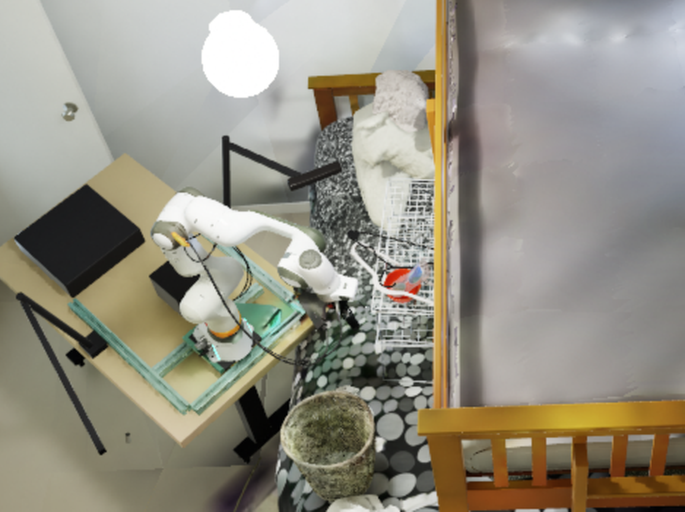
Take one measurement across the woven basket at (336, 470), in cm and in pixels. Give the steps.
Physical span ≈ 26.7 cm
Edges: (287, 455), (375, 436)
Span in the image = √((375 - 287)² + (455 - 436)²) = 90 px
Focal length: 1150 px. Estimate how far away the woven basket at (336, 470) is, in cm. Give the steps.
Distance = focal length × physical span / span in the image = 1150 × 26.7 / 90 = 341.2 cm
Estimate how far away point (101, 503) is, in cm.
461.6
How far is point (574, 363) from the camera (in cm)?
282.8
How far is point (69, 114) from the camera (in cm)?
465.9
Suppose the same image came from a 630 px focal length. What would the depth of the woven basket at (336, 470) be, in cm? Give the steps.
Distance = focal length × physical span / span in the image = 630 × 26.7 / 90 = 186.9 cm
